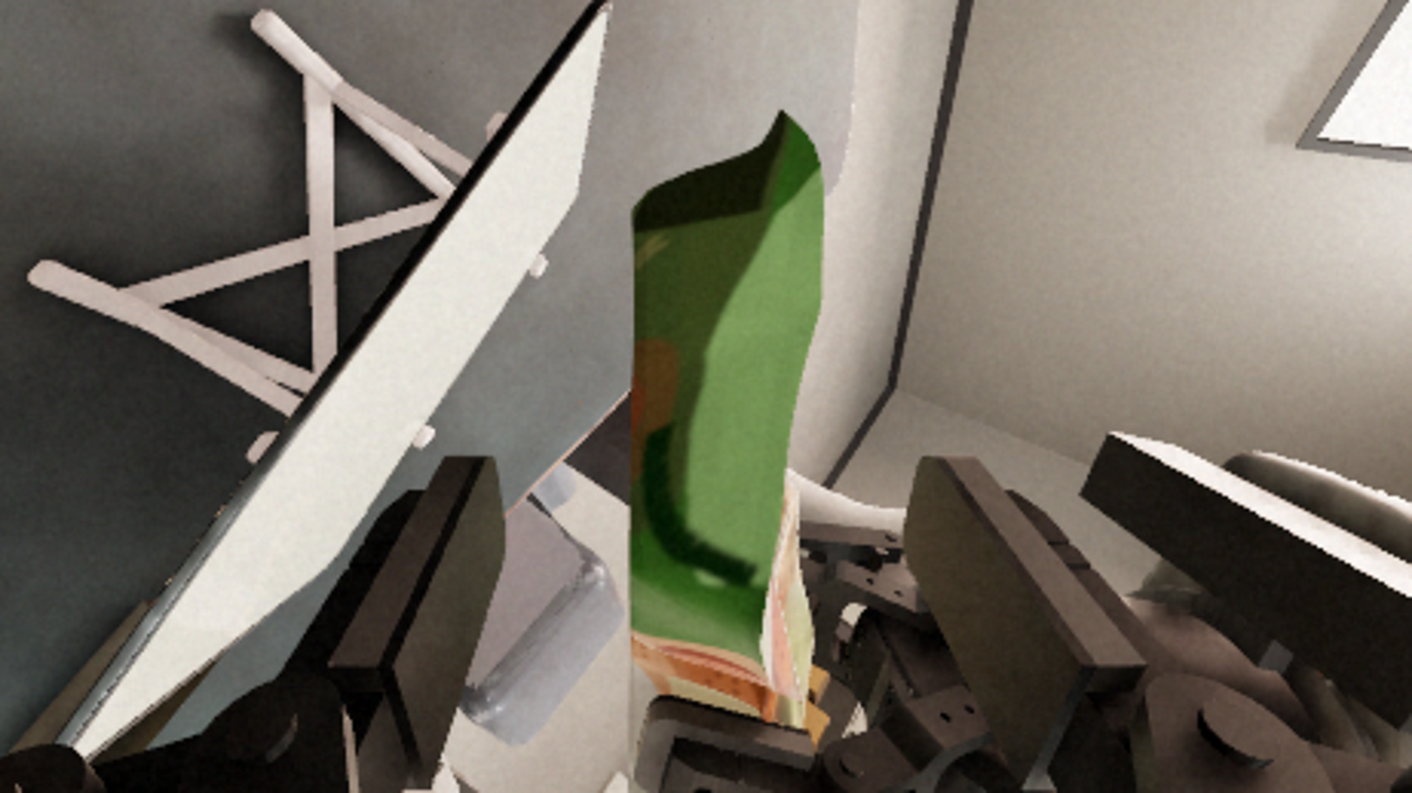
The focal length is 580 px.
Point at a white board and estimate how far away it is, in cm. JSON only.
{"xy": [163, 644], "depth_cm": 17.4}
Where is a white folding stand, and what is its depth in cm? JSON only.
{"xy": [90, 295], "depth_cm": 24.7}
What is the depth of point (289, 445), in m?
0.17
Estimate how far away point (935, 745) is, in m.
0.13
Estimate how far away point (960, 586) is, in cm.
8.0
